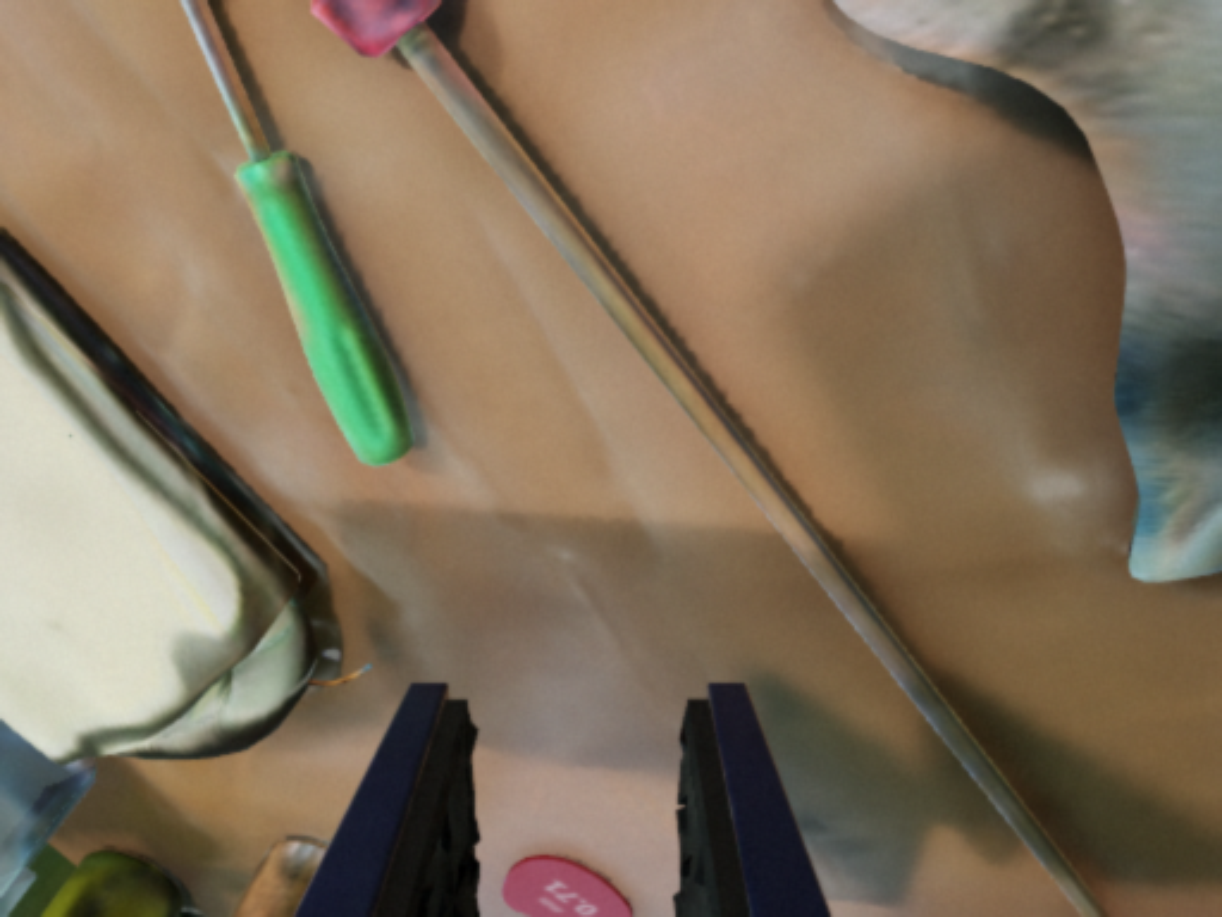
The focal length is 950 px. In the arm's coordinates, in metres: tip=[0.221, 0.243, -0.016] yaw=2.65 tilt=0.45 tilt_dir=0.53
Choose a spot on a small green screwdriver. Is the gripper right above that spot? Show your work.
Small green screwdriver: at (359, 411)
Going straight down, the gripper lands at: (677, 489)
Error right in the image ≈ -0.042 m
Error up in the image ≈ 0.013 m
Image right, in the arm's axes = (cos(yaw), sin(yaw)) = (cos(2.65), sin(2.65)) = (-0.882, 0.472)
Image up, in the arm's axes = (-sin(yaw), cos(yaw)) = (-0.472, -0.882)
Move = error right × image right + error up × image up = -0.042 × (-0.882, 0.472) + 0.013 × (-0.472, -0.882) = (0.031, -0.031) m
Target = tip + move = (0.221, 0.243) + (0.031, -0.031) = (0.252, 0.212) m
Length of the move = √(0.031² + (-0.031)²) = 0.044 m
Lined up (within 0.02 m)? 0.044 ≥ 0.02, so no
